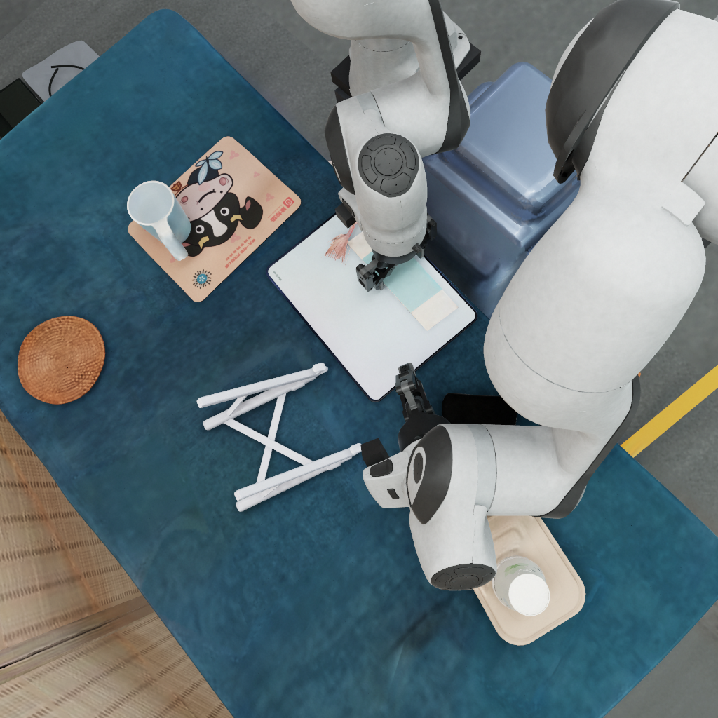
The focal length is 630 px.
What's the distance to the white whiteboard at [374, 320] from the camera position? 103.3 centimetres
what is distance of the paper cup at [529, 595] to the camera 79.2 centimetres
Estimate depth: the white foldable stand at [295, 477]. 90.6 centimetres
Guess how far the brown woven round coaster at [67, 355] is from the lens. 106.8 centimetres
So which is further, point [674, 57] or point [594, 502]? point [594, 502]
depth of the light blue cup at [165, 226] 99.0 centimetres
